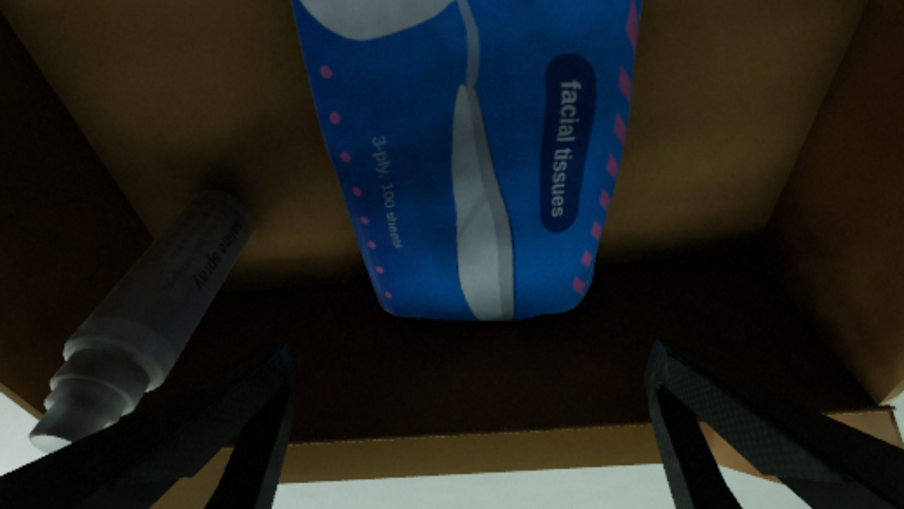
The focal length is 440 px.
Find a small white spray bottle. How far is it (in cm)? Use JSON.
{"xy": [138, 332], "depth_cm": 13.3}
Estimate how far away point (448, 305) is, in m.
0.19
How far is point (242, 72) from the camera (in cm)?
15.9
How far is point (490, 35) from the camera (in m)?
0.12
